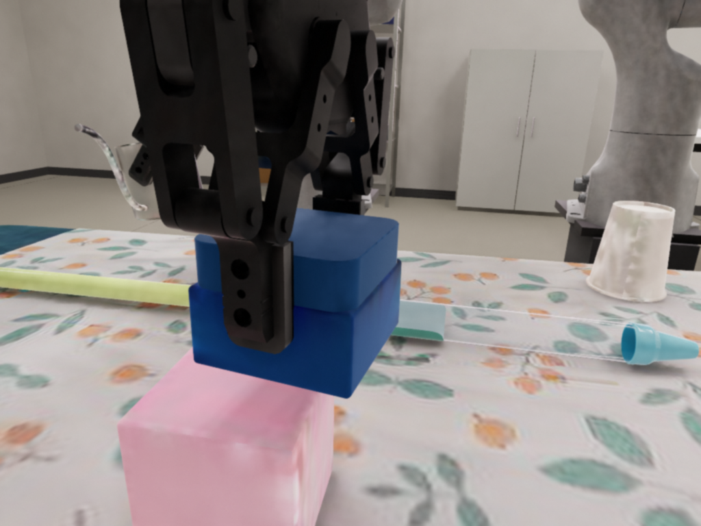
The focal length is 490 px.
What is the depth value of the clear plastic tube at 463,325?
around 378 millimeters
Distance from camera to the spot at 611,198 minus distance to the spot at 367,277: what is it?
around 550 millimeters
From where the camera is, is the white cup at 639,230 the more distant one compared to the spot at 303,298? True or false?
true
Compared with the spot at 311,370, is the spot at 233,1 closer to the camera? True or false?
true
